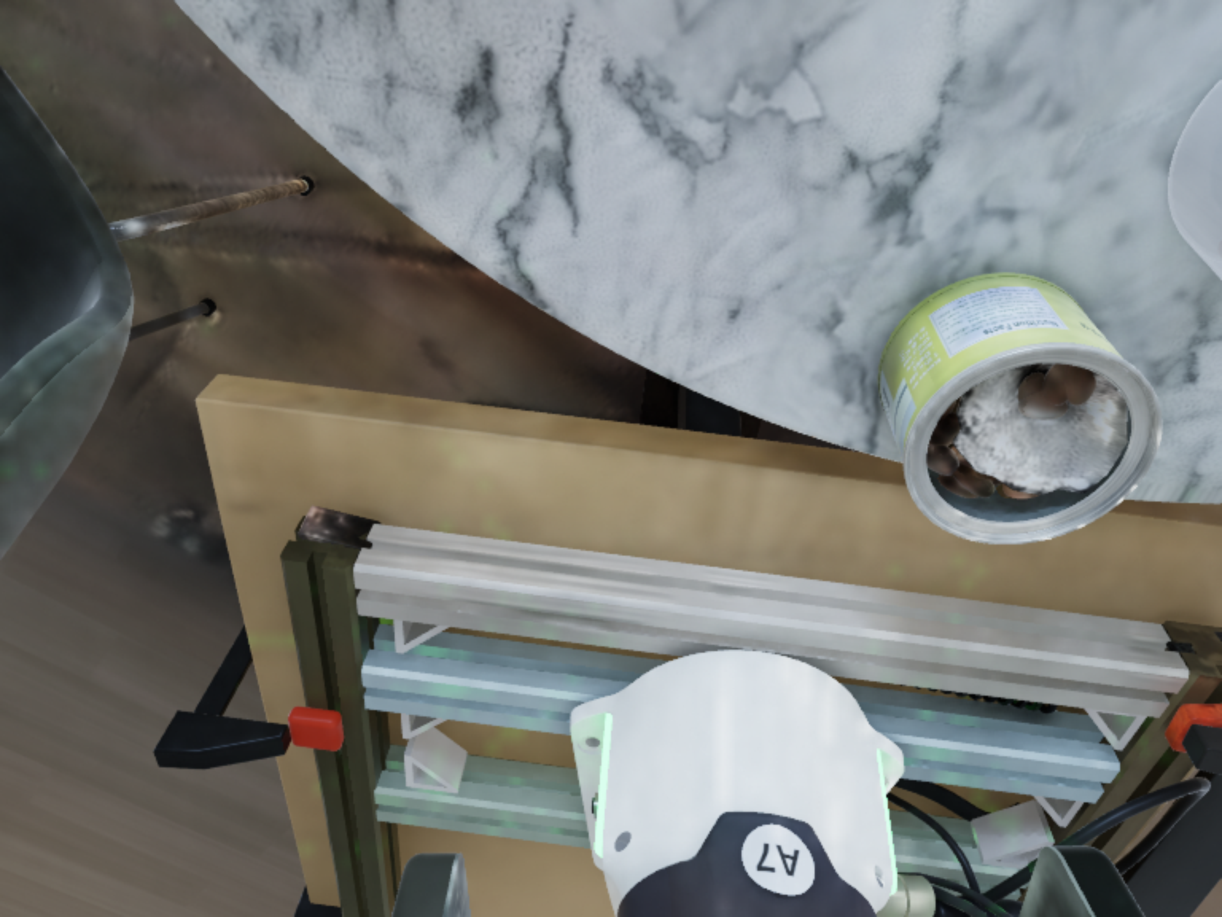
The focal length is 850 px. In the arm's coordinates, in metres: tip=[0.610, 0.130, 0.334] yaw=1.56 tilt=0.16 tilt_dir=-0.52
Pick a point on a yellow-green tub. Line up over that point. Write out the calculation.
Yellow-green tub: pixel (937, 358)
Where the gripper would land: (710, 213)
Error right in the picture ≈ 0.083 m
Error up in the picture ≈ -0.036 m
Picture right, in the arm's axes = (cos(yaw), sin(yaw)) = (cos(1.56), sin(1.56)) = (0.011, 1.000)
Picture up, in the arm's axes = (-sin(yaw), cos(yaw)) = (-1.000, 0.011)
Move = error right × picture right + error up × picture up = 0.083 × (0.011, 1.000) + (-0.036) × (-1.000, 0.011) = (0.037, 0.083) m
Goal = tip + move = (0.610, 0.130) + (0.037, 0.083) = (0.647, 0.213) m
Length of the move = √(0.037² + 0.083²) = 0.091 m
Lined up already (within 0.02 m)? 0.091 ≥ 0.02, so no
